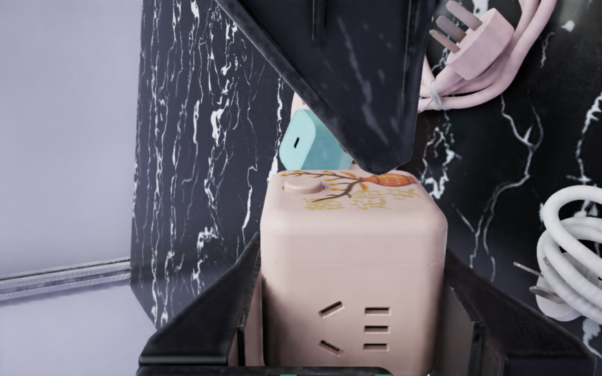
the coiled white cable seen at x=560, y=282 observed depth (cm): 23.7
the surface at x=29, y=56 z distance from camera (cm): 77.1
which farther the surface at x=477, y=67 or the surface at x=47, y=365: surface at x=47, y=365
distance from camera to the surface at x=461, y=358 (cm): 15.0
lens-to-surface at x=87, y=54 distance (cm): 81.3
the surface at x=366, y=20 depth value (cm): 12.0
